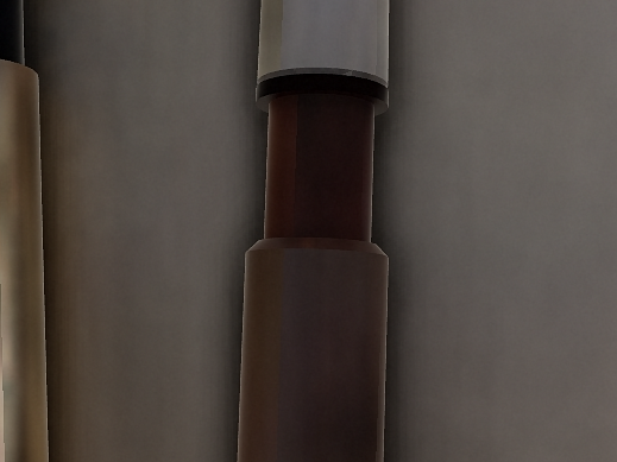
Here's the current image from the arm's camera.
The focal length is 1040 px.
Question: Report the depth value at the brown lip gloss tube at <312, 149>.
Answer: 100 millimeters

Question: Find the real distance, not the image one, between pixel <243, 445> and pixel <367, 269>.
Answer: 21 millimeters

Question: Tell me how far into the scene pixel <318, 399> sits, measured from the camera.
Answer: 96 millimeters

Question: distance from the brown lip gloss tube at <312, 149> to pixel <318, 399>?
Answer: 24 millimeters

